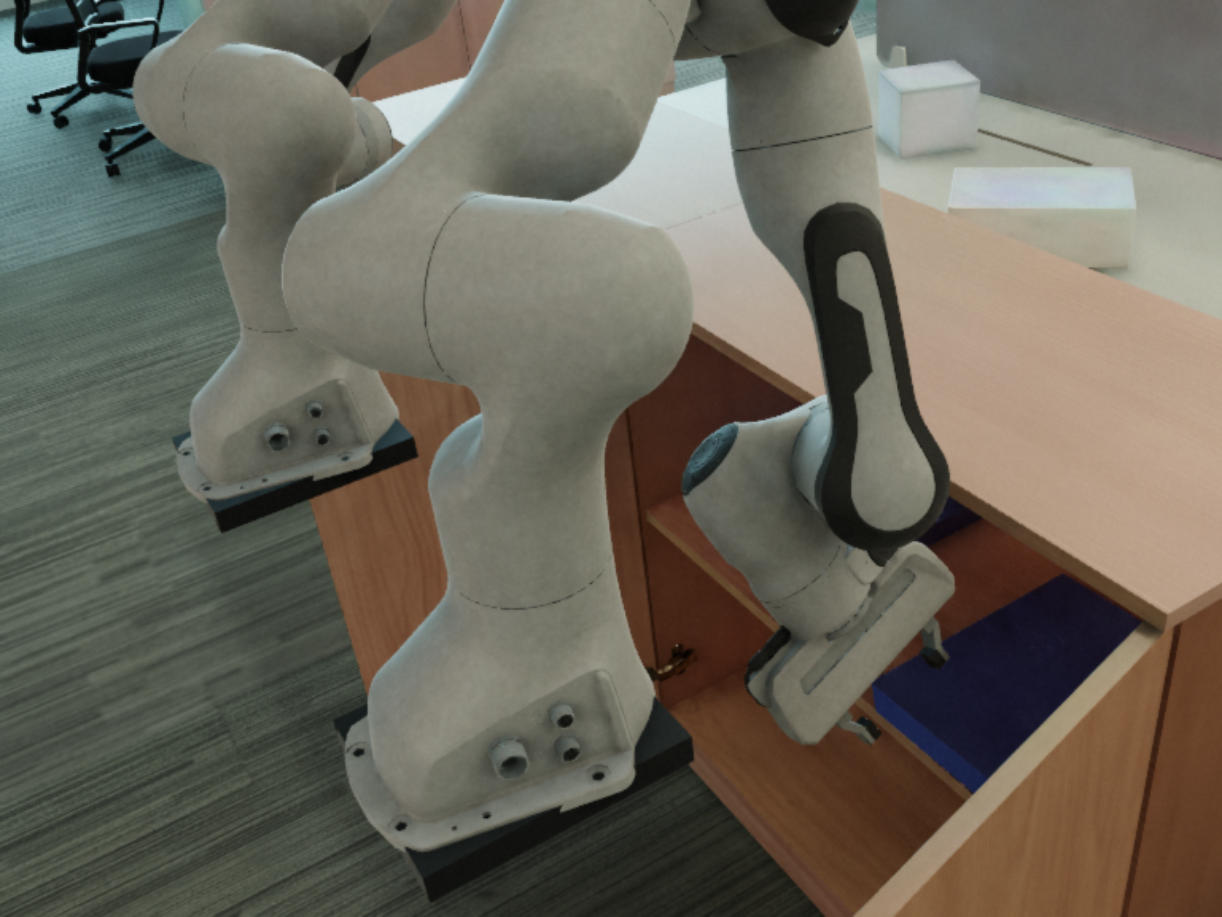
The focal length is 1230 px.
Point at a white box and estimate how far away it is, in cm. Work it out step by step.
Position in the image: (928, 102)
Endpoints: (878, 116), (978, 102)
Apparent size = sqrt((978 - 878)**2 + (116 - 102)**2) = 101 px
Actual size ~ 18.4 cm
Distance from the camera = focal length * actual size / apparent size = 1230 * 18.4 / 101 = 224.1 cm
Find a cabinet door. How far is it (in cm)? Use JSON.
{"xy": [1081, 785], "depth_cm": 93.2}
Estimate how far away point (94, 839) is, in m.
2.038
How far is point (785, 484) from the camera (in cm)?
100.0
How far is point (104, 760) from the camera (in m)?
2.192
